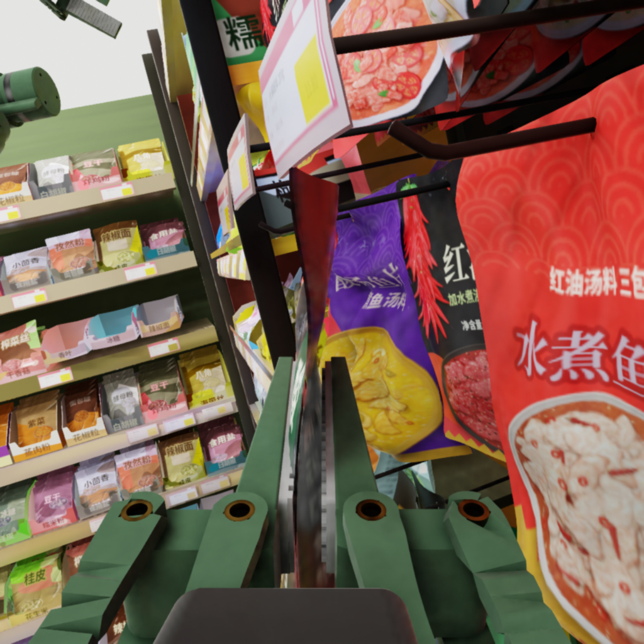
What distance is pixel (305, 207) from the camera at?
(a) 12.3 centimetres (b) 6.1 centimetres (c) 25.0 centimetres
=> (a)
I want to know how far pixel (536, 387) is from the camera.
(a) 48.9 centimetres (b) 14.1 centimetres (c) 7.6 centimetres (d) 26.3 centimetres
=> (d)
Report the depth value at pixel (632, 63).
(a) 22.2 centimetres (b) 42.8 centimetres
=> (b)
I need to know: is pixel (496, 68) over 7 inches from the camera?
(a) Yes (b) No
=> (a)
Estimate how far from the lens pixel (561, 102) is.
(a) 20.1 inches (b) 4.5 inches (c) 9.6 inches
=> (a)
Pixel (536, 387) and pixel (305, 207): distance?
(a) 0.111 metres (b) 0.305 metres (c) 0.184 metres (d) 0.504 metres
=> (c)
